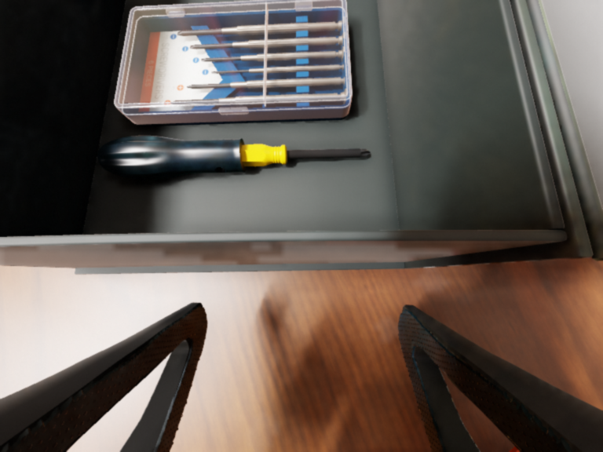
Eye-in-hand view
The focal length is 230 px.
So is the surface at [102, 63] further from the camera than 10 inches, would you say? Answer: No
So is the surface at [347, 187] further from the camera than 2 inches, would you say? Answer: Yes
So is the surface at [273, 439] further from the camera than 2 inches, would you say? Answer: Yes
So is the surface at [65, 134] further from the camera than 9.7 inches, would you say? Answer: No
